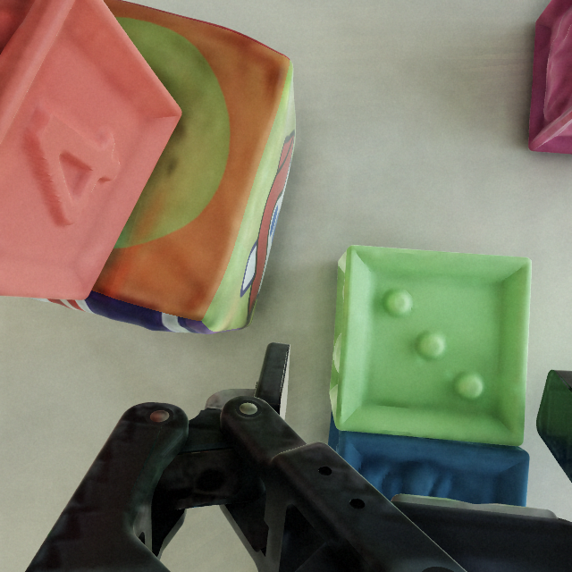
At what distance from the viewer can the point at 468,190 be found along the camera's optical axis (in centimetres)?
20.4

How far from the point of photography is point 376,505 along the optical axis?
0.08 meters

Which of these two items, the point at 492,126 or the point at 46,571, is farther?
the point at 492,126

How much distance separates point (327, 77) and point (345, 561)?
0.18m

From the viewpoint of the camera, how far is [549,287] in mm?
201

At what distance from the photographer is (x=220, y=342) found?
0.21m

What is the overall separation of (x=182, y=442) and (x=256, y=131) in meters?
0.08

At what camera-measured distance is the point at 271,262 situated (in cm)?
20.8

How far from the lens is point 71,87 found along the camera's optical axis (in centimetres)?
9.3

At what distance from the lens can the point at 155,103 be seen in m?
0.12

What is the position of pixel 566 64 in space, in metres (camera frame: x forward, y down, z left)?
(0.176, -0.075, -0.095)

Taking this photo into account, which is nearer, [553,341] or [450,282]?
[450,282]

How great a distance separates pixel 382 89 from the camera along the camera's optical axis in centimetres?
20.9

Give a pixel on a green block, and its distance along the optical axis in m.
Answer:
[412,364], 0.152 m

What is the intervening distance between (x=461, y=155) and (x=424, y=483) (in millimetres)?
126

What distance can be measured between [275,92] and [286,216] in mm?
82

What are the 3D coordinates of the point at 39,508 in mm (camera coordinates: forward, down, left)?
(209, 90, 100)

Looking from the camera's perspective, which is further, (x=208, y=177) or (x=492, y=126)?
(x=492, y=126)
